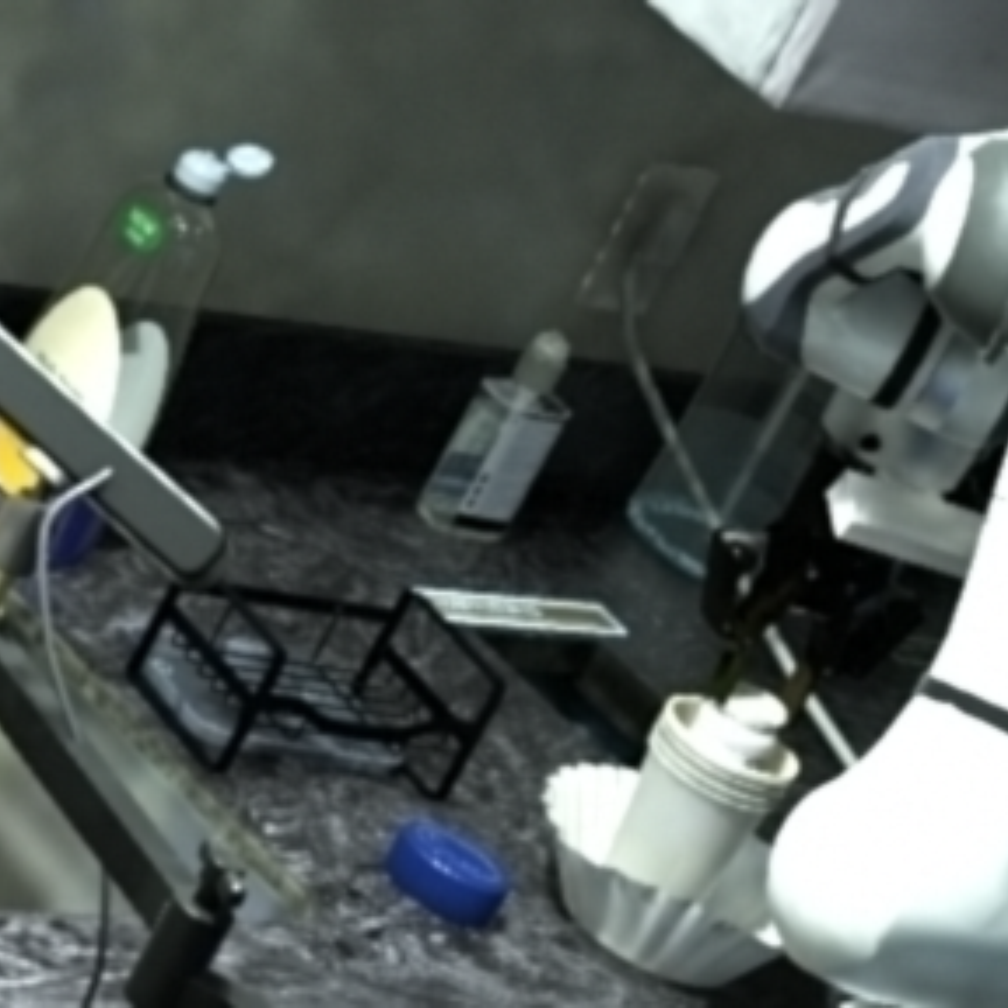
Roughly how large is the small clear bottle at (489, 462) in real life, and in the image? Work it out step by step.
Physical size ~ 15.5 cm
Opposite edges: (450, 534), (562, 333)
Size in pixels = sqrt((562 - 450)**2 + (534 - 333)**2) = 230 px
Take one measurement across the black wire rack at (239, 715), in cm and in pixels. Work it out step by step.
Physical size ~ 22.3 cm
Opposite edges: (129, 658), (500, 705)
Size in pixels = sqrt((500 - 129)**2 + (705 - 658)**2) = 374 px
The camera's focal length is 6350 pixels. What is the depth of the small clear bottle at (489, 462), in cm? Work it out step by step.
Distance from the camera = focal length * physical size / size in pixels = 6350 * 15.5 / 230 = 427.9 cm
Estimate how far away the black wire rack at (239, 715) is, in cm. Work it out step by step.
Distance from the camera = focal length * physical size / size in pixels = 6350 * 22.3 / 374 = 378.6 cm
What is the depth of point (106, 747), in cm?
372.2
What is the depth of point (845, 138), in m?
4.38
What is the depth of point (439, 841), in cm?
368.5
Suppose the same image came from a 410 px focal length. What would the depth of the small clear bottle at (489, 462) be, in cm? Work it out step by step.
Distance from the camera = focal length * physical size / size in pixels = 410 * 15.5 / 230 = 27.6 cm
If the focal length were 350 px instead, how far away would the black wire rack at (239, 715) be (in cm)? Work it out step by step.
Distance from the camera = focal length * physical size / size in pixels = 350 * 22.3 / 374 = 20.9 cm
